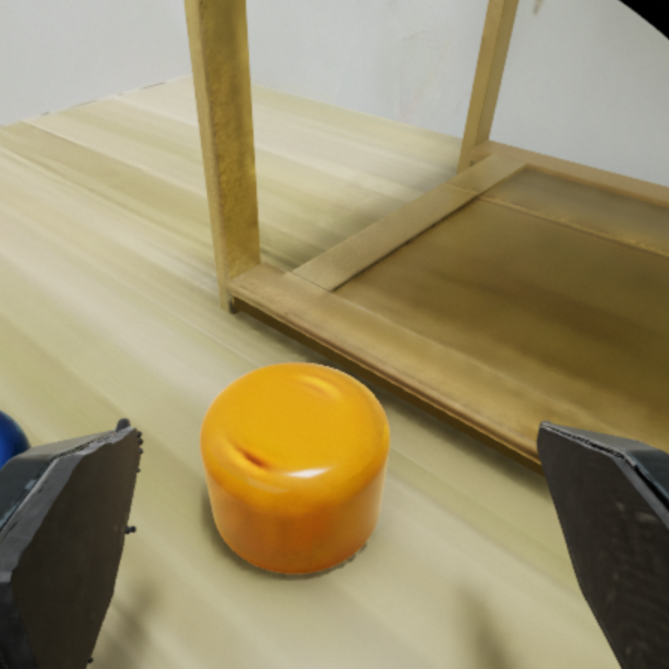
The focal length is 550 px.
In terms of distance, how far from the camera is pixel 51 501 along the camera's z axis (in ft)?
0.227

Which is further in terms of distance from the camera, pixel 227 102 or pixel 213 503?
pixel 227 102

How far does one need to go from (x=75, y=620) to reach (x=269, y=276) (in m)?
0.175

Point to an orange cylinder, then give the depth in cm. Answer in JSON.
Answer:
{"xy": [252, 539], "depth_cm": 13.9}

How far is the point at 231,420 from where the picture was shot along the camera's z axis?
0.141 metres

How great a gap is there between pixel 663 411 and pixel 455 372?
0.219 ft

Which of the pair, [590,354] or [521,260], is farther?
[521,260]

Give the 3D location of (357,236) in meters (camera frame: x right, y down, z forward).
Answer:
(0.011, -0.045, 0.265)

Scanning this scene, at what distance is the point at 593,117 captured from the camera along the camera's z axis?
373 millimetres

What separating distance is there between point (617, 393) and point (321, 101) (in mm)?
408

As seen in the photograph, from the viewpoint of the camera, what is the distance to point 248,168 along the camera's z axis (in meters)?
0.217

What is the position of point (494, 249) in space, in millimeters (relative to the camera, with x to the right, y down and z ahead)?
(73, -38, 261)

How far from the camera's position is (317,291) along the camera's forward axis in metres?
0.227

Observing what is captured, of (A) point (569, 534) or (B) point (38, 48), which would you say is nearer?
(A) point (569, 534)

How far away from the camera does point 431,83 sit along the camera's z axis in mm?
433

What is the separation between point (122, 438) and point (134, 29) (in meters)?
0.523

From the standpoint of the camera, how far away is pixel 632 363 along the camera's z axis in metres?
0.199

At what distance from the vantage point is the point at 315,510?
0.422 ft
